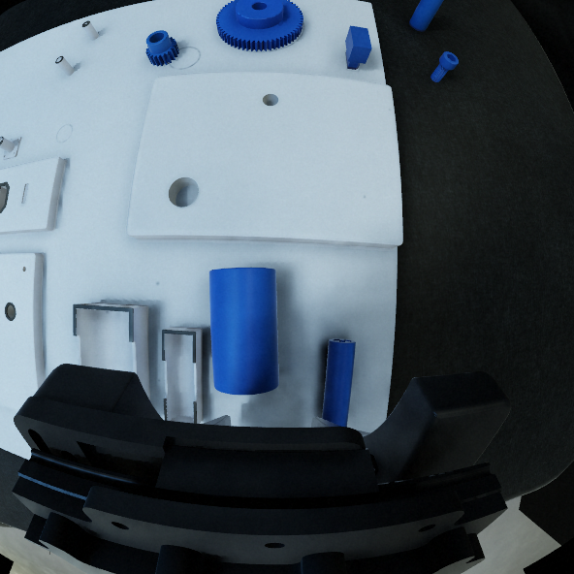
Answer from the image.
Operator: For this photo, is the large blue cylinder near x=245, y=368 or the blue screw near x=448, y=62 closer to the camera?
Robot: It's the large blue cylinder.
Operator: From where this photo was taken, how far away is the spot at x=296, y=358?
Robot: Around 0.168 m.
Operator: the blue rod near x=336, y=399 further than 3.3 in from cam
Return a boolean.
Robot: True
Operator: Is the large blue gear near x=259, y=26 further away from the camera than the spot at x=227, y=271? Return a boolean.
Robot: True
